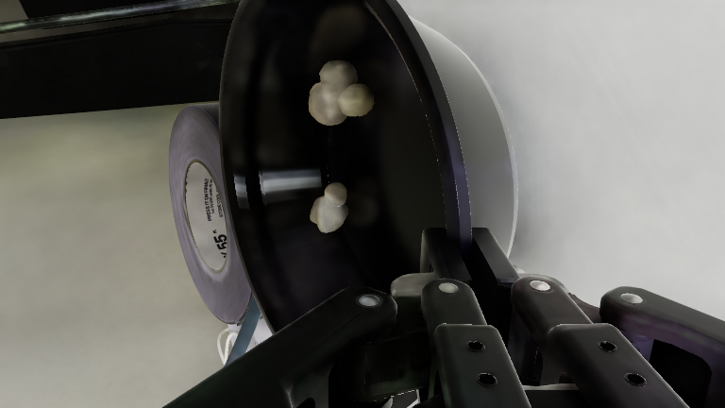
Is the spot at pixel (544, 122) or is the popcorn located at (343, 87) the farther one from the camera? Answer in a sentence.
The popcorn located at (343, 87) is further.
Give the depth of the spot at pixel (101, 403) relative to the camera. Tell me briefly.
Roughly 26.6 inches.
Judging by depth only, is the spot at pixel (677, 287) nearer to the viewer than the spot at pixel (172, 28)? (yes/no)
yes
